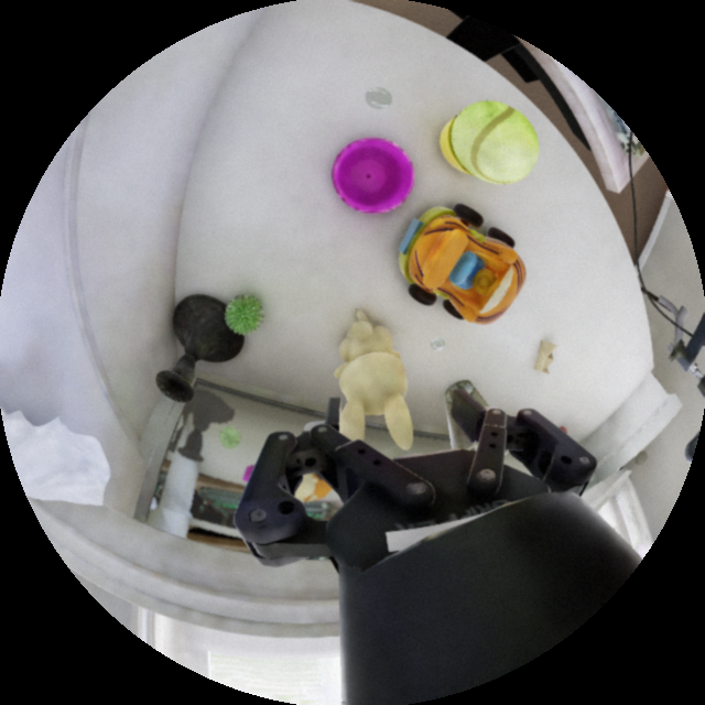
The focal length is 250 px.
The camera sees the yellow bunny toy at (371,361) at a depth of 20.3 centimetres.
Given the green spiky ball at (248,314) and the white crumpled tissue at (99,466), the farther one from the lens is the green spiky ball.
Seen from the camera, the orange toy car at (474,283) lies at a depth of 18.2 centimetres.
